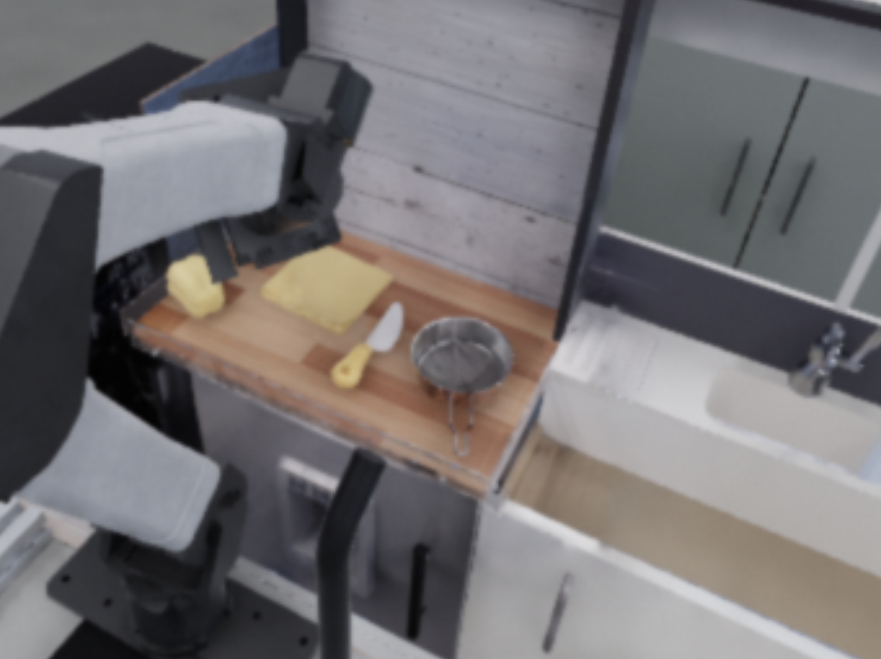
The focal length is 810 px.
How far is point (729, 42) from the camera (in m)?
0.658
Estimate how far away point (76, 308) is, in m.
0.311
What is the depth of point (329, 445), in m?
0.800
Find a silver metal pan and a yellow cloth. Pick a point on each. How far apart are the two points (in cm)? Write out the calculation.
Silver metal pan: at (468, 357), depth ~ 81.6 cm
Yellow cloth: at (339, 288), depth ~ 87.6 cm
Offset in the image plane ~ 15.4 cm
Depth offset = 87.6 - 81.6 = 6.0 cm
Distance = sqrt(offset in the image plane**2 + depth offset**2) = sqrt(15.4**2 + 6.0**2) = 16.5 cm
